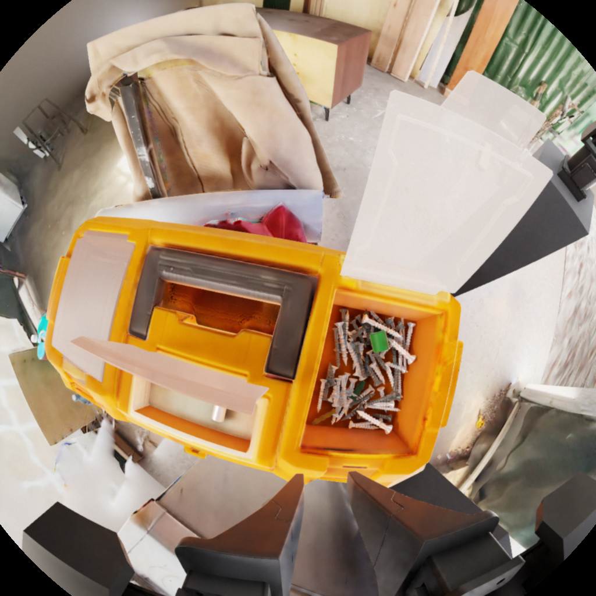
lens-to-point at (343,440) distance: 0.19 m
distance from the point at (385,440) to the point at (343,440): 0.04 m
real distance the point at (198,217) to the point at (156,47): 0.25 m
